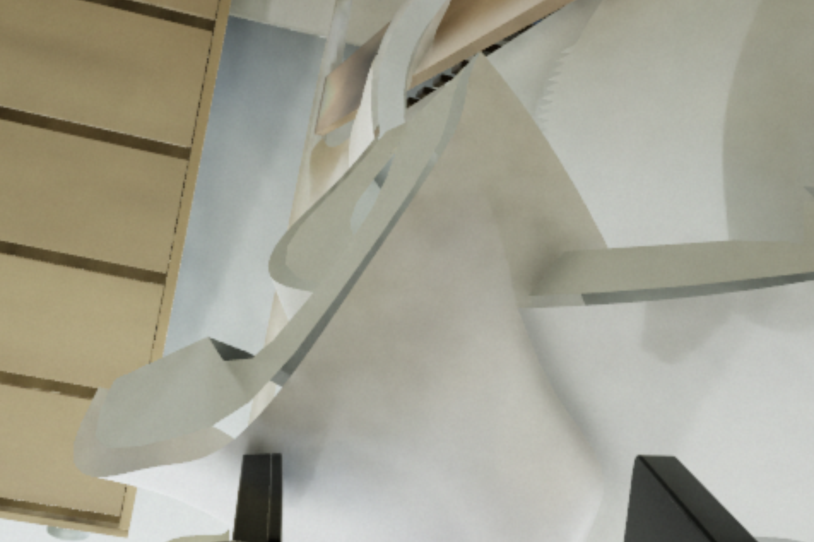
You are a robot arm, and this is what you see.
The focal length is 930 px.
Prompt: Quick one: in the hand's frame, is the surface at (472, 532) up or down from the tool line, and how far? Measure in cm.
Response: down: 1.7

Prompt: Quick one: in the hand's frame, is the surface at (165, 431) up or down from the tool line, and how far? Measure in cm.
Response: up: 0.7

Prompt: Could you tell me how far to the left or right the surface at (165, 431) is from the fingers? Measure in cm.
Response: left: 5.4

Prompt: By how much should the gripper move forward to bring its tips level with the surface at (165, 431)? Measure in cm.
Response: 1.3

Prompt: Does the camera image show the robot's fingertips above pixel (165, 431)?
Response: no

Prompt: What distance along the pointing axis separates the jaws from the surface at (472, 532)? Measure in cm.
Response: 1.5

